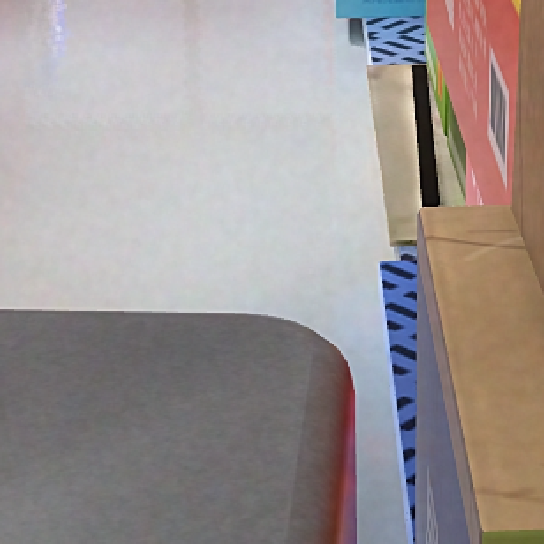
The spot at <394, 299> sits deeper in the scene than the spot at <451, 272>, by 935 mm.
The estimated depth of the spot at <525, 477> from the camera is 416 mm.
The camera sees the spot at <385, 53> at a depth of 1942 mm.
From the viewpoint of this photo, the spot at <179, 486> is 799 mm away.
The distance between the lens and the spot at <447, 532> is 478 mm.
